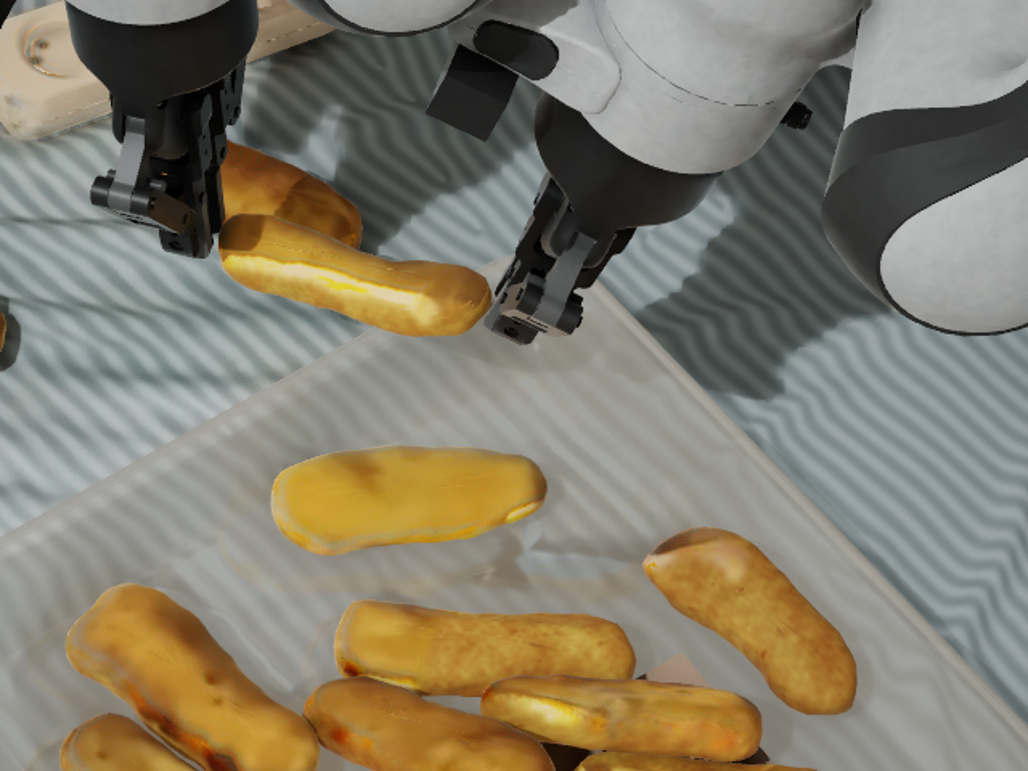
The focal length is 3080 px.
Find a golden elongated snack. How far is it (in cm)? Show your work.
Location: (445, 481)
Edge pixels: (271, 511), (544, 477)
Size in pixels = sqrt((544 - 271)^2 + (511 - 477)^2) = 275 px
Real size: about 12.1 cm
Distance = focal length * real size / size in pixels = 3080 * 12.1 / 275 = 135.5 cm
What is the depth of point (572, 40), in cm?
110.6
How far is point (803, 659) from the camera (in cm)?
130.9
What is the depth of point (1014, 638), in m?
1.355
